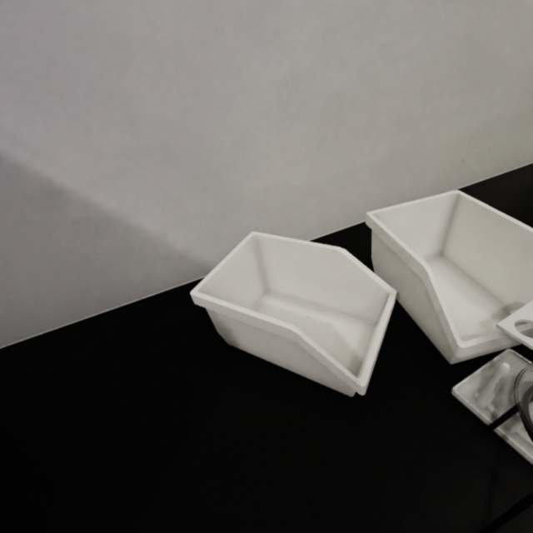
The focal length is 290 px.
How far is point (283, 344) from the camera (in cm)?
33.4
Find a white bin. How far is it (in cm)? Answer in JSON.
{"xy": [297, 317], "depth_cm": 45.0}
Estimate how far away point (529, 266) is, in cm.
36.1
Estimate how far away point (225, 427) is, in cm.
34.0
